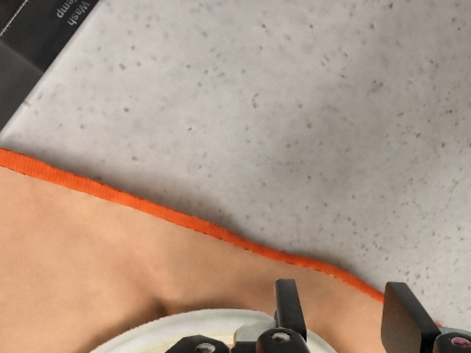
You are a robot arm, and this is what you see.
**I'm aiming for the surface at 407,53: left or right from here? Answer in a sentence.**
The side of the gripper that the surface at 407,53 is on is the right.

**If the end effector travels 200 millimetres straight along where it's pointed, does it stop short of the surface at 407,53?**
nope

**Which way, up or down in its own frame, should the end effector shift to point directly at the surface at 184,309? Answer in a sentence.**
For pointing at the surface at 184,309, the required vertical shift in gripper coordinates is down.

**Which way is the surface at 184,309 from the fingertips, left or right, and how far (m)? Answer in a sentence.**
Seen from the wrist camera, the surface at 184,309 is offset from the fingertips by 0.058 metres to the left.

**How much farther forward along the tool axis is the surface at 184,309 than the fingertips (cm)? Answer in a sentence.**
The fingertips would draw even with the surface at 184,309 after a forward move of 4.4 centimetres.

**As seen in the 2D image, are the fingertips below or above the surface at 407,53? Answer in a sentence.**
The fingertips appear below the surface at 407,53 in the 2D image.

